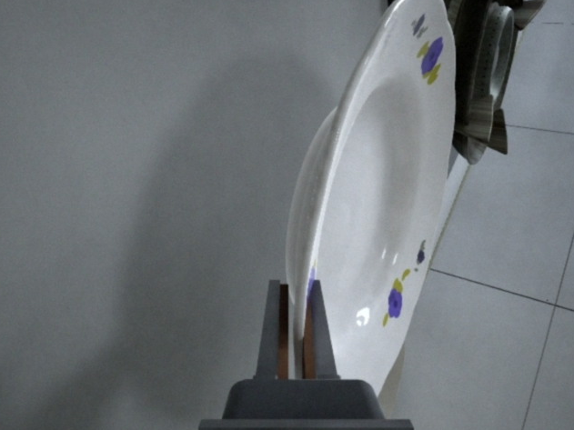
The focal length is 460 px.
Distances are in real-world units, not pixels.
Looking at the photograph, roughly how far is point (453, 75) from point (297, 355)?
0.616ft

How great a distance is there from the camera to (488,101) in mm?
465

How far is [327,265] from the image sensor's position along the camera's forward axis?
0.719 ft

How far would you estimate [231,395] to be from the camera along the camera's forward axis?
71 mm

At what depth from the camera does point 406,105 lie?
240 mm

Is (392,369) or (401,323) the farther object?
(392,369)

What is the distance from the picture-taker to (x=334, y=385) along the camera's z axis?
7.3cm

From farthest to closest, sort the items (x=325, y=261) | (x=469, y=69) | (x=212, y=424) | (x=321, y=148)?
(x=469, y=69), (x=325, y=261), (x=321, y=148), (x=212, y=424)

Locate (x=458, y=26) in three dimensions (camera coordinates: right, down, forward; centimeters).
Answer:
(16.3, -17.9, 43.7)

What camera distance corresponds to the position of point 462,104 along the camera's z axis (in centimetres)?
44.2

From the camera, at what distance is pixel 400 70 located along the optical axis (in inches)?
8.03

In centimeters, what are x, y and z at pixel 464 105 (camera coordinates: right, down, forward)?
(17.0, -10.4, 44.1)

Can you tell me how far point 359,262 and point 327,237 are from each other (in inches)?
2.28

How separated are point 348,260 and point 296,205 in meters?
0.075

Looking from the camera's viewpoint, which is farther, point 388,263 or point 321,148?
point 388,263

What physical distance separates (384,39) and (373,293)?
155 mm

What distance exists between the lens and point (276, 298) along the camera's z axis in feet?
0.504

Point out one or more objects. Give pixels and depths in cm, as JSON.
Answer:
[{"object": "white scalloped plate", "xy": [374, 130], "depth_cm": 23.7}]
